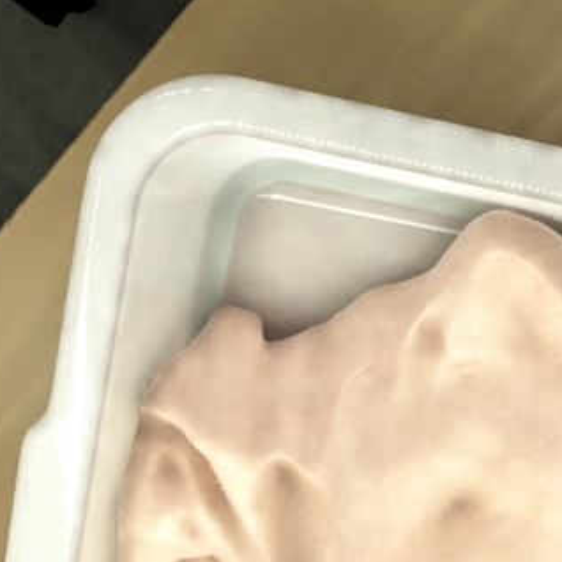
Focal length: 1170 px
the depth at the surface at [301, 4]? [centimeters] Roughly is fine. about 38 cm
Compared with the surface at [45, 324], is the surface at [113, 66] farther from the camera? yes
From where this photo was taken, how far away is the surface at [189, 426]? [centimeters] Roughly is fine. about 32 cm
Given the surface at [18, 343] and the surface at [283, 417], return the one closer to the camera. the surface at [283, 417]
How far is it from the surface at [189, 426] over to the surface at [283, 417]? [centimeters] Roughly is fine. about 3 cm
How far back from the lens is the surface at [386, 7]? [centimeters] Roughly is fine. about 38 cm
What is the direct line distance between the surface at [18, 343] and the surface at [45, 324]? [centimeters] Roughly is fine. about 1 cm
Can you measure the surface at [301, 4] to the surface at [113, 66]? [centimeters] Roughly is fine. about 75 cm
